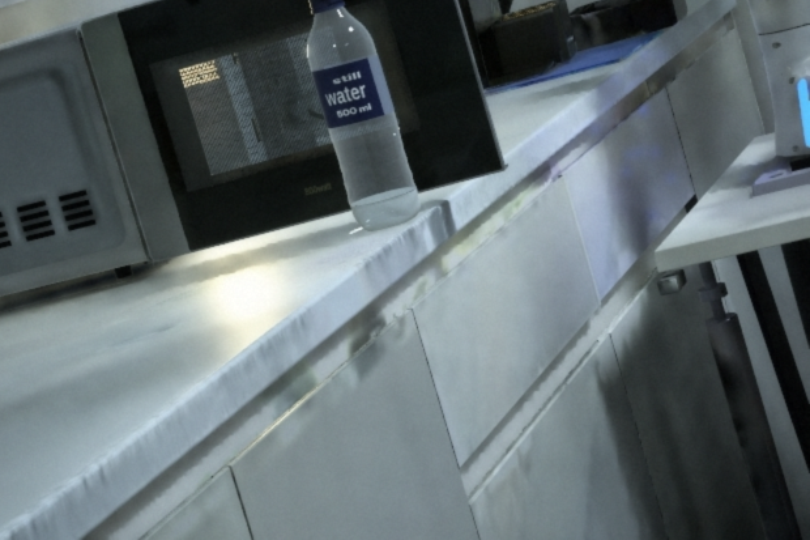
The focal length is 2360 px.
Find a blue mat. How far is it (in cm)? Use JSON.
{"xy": [597, 56], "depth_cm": 314.4}
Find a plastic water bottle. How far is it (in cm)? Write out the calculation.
Location: (332, 58)
Endpoints: (326, 126), (394, 110)
Span in pixels = sqrt((394 - 326)**2 + (126 - 110)**2) = 70 px
True span ~ 6.3 cm
Depth = focal length * true span / span in pixels = 2360 * 6.3 / 70 = 212.4 cm
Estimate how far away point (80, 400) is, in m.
1.73
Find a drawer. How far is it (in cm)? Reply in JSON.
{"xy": [486, 327], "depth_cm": 226.0}
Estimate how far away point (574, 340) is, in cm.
259.0
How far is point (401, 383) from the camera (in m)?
2.02
